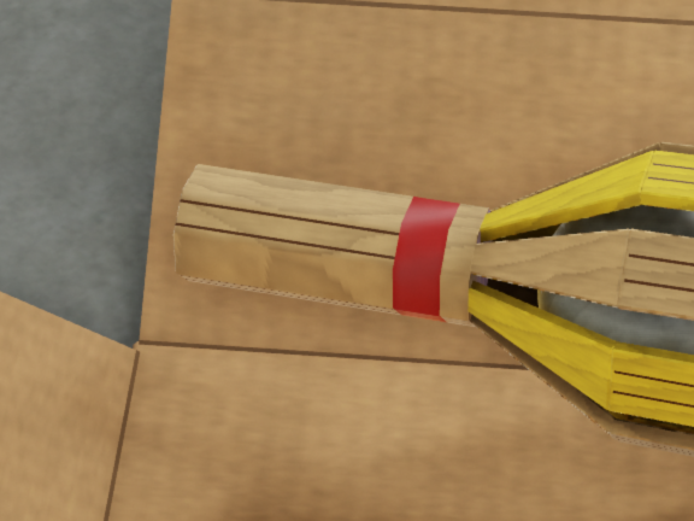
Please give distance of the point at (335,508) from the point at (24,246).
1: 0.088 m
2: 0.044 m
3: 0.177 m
1
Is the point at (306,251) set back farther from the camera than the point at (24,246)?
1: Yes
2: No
2
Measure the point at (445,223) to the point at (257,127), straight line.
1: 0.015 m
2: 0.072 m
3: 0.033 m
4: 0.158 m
2
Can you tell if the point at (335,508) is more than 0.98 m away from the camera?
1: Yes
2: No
2
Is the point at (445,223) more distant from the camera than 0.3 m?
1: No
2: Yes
2
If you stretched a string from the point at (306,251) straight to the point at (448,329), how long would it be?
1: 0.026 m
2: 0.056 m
2
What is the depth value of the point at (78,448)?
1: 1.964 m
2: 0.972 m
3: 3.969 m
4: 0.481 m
4
